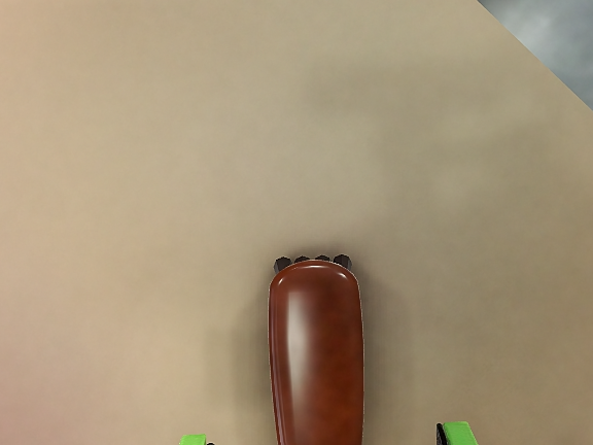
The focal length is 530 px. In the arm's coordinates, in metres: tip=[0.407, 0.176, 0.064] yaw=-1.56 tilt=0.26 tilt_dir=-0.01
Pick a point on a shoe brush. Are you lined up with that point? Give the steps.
Shoe brush: at (302, 304)
Going straight down, the gripper lands at: (323, 406)
Error right in the image ≈ -0.006 m
Error up in the image ≈ 0.036 m
Image right, in the arm's axes = (cos(yaw), sin(yaw)) = (cos(-1.56), sin(-1.56)) = (0.011, -1.000)
Image up, in the arm's axes = (-sin(yaw), cos(yaw)) = (1.000, 0.011)
Move = error right × image right + error up × image up = -0.006 × (0.011, -1.000) + 0.036 × (1.000, 0.011) = (0.036, 0.006) m
Target = tip + move = (0.407, 0.176) + (0.036, 0.006) = (0.443, 0.182) m
Length of the move = √(0.036² + 0.006²) = 0.036 m
Lined up (within 0.02 m)? 0.036 ≥ 0.02, so no
